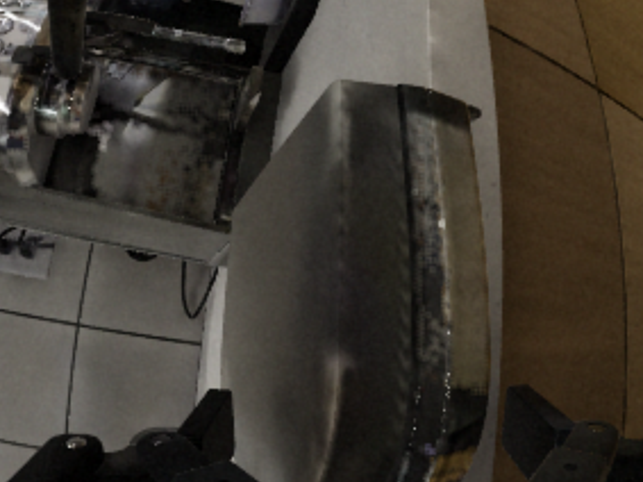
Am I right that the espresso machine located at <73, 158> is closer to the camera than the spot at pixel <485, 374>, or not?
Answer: no
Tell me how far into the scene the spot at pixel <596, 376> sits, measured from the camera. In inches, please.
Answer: approximately 9.7 inches
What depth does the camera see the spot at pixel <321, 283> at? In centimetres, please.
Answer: approximately 12.0 centimetres
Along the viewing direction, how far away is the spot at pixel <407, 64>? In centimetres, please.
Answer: approximately 21.4 centimetres
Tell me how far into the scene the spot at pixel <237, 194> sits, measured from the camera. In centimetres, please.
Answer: approximately 43.9 centimetres
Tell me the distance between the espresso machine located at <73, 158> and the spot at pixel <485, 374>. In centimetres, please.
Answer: approximately 41.3 centimetres
